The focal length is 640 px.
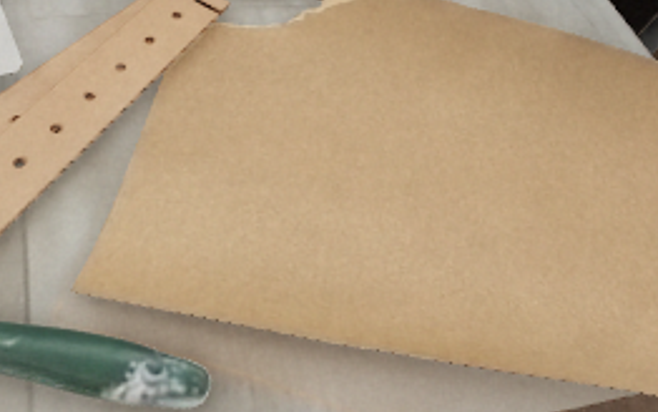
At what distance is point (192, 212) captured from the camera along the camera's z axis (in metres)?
0.271

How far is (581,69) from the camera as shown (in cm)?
37.6

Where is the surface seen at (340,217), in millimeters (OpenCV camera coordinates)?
(3, 5, 290)

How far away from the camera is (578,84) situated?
0.372 metres

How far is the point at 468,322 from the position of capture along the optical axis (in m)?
0.269

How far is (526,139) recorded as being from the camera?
1.134ft

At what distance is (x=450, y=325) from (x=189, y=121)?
0.480ft

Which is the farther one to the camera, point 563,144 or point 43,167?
point 563,144

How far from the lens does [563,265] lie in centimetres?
30.9

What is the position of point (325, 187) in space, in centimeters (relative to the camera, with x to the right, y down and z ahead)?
(-0.4, -0.9, 29.8)

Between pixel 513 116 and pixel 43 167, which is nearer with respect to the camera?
pixel 43 167

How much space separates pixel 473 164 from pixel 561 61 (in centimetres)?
9.4

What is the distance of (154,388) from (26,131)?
12.9 cm

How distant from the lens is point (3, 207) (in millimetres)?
245

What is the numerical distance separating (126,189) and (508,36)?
0.228m

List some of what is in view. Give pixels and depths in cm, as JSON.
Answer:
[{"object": "large tan paper sheet", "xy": [320, 199], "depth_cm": 29.3}]

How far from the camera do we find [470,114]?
346 millimetres
